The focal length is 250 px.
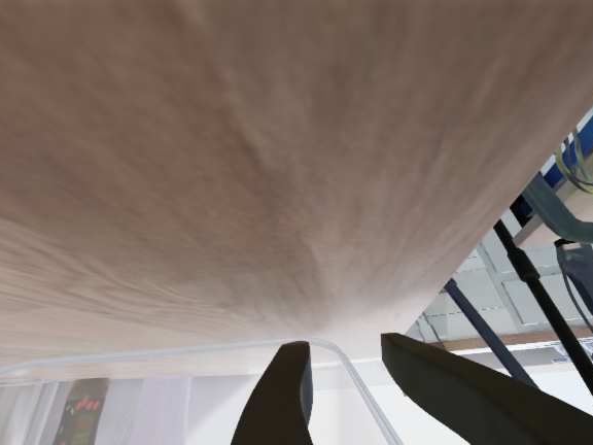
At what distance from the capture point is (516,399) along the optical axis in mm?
70

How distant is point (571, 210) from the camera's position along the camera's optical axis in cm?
34.3

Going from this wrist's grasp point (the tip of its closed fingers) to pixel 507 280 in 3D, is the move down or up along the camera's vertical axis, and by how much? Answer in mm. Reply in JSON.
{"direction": "down", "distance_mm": 120}

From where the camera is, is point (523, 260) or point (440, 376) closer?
point (440, 376)

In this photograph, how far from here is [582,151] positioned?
278 millimetres

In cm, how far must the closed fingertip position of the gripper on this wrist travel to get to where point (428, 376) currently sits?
4.8

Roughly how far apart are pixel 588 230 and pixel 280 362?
0.397m

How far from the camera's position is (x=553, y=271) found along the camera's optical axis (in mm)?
796

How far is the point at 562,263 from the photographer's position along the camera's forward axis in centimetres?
39.4

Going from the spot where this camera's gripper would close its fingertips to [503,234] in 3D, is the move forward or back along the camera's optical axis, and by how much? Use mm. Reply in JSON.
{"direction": "forward", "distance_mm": 454}

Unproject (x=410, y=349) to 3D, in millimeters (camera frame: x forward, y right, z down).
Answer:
(105, 49, 53)

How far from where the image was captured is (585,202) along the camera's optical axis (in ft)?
1.073

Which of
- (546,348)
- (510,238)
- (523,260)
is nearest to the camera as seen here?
(523,260)

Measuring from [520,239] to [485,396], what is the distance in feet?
1.600

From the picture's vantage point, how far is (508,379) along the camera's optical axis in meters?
0.079

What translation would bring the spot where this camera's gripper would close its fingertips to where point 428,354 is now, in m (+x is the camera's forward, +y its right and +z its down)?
(-0.035, 0.027, -0.017)

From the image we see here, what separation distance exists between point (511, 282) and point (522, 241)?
516 millimetres

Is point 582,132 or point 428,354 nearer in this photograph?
point 428,354

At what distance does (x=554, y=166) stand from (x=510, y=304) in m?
0.668

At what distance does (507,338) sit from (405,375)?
35.56 inches

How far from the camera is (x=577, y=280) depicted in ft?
1.240

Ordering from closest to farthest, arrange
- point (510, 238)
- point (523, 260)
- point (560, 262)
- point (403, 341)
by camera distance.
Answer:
1. point (403, 341)
2. point (560, 262)
3. point (523, 260)
4. point (510, 238)

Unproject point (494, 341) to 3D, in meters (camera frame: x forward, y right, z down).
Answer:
(0.419, 0.338, 0.198)

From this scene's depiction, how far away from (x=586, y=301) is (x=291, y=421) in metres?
0.531

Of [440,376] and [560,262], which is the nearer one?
[440,376]

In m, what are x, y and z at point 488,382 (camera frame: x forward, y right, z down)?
(0.078, 0.061, 0.050)

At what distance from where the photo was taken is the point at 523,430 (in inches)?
2.36
